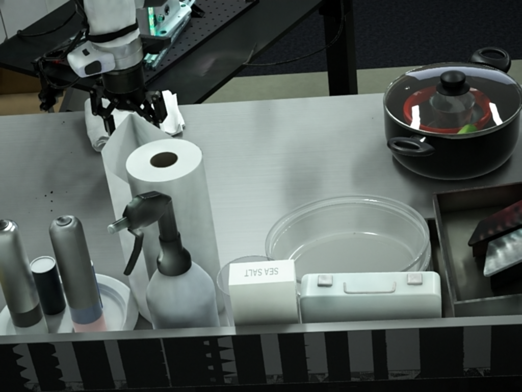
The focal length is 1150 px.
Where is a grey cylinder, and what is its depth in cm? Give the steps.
Pixel: (67, 260)
Endpoints: (61, 279), (93, 271)
Apparent size = √((93 − 61)² + (279 − 271)²) = 33 px
Physical size ≈ 4.9 cm
Distance = focal length × physical size / apparent size = 1150 × 4.9 / 33 = 170.8 cm
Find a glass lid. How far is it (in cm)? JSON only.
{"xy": [484, 100], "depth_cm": 200.4}
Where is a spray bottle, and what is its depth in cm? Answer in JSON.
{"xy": [190, 291], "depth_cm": 164.5}
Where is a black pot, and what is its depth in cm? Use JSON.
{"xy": [465, 161], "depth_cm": 198.9}
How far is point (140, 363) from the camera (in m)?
1.666
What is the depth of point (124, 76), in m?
2.038
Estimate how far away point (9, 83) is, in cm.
325.8
